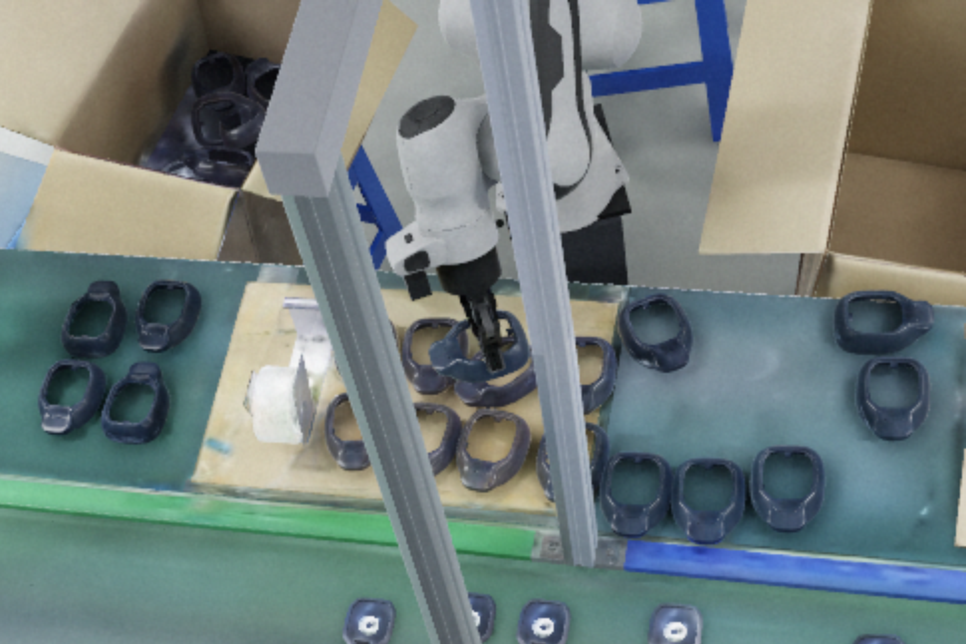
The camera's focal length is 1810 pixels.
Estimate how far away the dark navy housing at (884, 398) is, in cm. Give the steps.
Physical size ~ 8.9 cm
Edge pixels: (854, 398), (929, 398)
Size in the image = 929 - 854 = 75 px
Distance = focal length * physical size / size in the image = 1810 * 8.9 / 75 = 214.8 cm
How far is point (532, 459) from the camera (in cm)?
232.7
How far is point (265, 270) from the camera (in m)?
2.582
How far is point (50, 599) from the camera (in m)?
2.377
